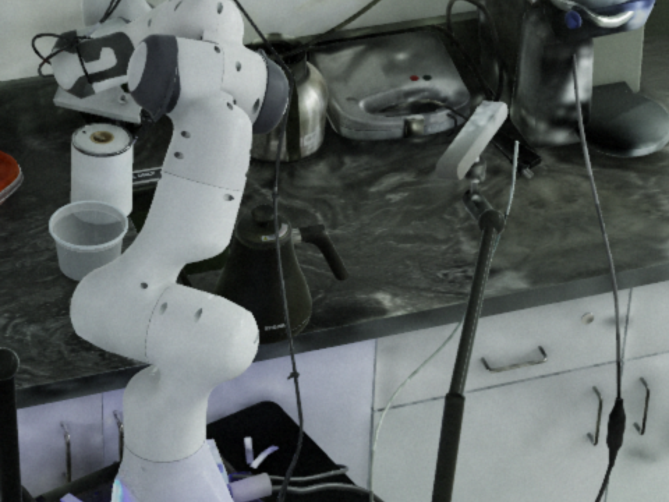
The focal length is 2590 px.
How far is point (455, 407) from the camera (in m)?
3.406
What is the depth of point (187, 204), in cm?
333.9
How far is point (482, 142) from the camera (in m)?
3.639
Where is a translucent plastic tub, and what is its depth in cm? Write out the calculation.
Location: (87, 233)
Endpoints: (55, 247), (128, 226)
Apparent size = sqrt((128 - 55)^2 + (247 - 226)^2) = 76 px
Physical size: about 11.1 cm
Depth = focal length * physical size / apparent size = 2590 * 11.1 / 76 = 378.3 cm
